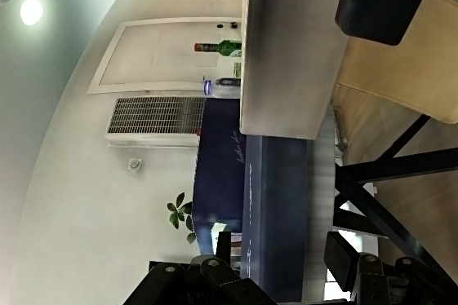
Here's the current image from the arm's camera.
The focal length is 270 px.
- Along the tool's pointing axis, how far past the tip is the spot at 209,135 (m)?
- ~0.382 m
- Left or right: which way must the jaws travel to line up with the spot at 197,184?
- left
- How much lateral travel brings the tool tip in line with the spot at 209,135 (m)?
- 0.069 m to the left
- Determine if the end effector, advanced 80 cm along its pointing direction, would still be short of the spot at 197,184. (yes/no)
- no
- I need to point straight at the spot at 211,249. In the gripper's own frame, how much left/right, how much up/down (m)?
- 0.071 m to the left, 0.199 m down
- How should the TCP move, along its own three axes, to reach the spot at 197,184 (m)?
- 0.087 m to the left, 0.032 m down, 0.312 m forward
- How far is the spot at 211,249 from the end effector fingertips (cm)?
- ~44.7 cm
